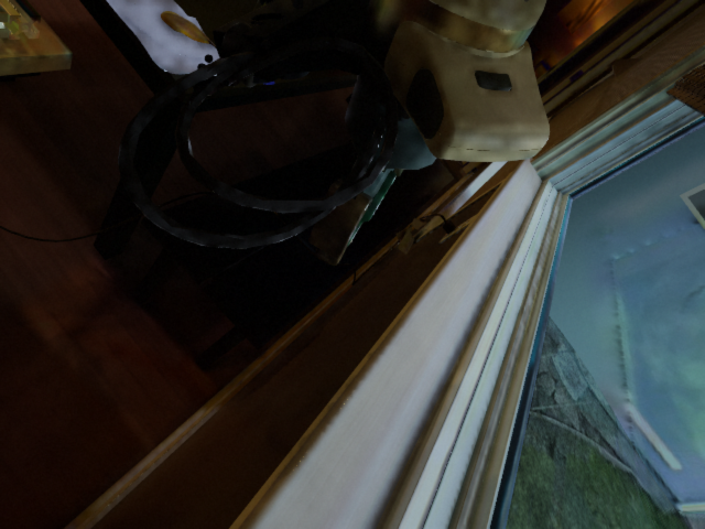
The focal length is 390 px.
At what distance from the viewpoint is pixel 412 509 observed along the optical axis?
312mm

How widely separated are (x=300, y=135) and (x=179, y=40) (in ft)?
4.761

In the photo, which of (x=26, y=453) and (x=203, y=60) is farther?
(x=26, y=453)

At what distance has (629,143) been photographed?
997 mm

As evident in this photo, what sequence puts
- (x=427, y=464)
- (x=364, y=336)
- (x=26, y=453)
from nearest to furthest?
1. (x=427, y=464)
2. (x=364, y=336)
3. (x=26, y=453)

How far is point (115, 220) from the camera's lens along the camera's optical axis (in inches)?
43.41

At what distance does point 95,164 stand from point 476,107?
5.038 feet

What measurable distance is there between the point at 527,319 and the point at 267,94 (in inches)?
33.24

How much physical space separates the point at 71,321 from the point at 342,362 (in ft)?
2.953

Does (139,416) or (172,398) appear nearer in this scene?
(139,416)

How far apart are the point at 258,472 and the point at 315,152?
1.986m

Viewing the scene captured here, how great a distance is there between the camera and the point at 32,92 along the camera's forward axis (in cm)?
133.6

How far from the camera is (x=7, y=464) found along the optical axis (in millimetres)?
893

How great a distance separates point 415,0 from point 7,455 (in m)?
1.228

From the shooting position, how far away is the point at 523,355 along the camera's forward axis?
1.673ft

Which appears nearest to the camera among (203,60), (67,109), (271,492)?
(271,492)

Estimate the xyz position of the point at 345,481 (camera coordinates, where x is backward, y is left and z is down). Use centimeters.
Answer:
(-31.0, 0.6, 17.2)

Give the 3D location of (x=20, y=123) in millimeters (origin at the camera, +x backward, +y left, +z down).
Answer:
(-1261, 1070, -453)

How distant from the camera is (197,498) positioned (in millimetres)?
518

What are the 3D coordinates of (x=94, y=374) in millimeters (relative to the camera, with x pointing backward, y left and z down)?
(-1078, 711, 302)

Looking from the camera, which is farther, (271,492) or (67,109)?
(67,109)

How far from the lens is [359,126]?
0.840 ft

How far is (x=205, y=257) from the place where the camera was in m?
0.933
